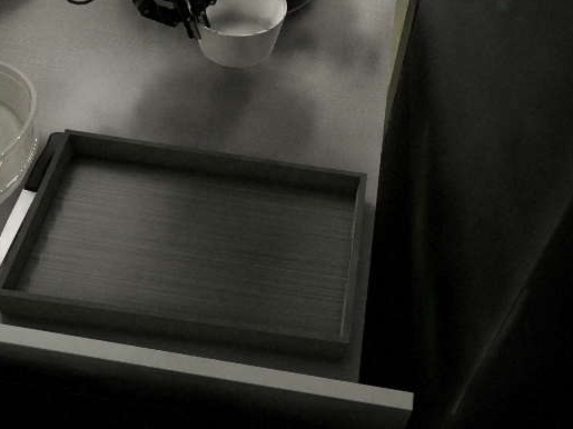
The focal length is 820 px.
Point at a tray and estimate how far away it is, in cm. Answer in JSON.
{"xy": [67, 258], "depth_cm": 93.6}
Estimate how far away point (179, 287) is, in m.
0.930
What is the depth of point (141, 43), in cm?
119.2
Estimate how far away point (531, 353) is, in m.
0.738
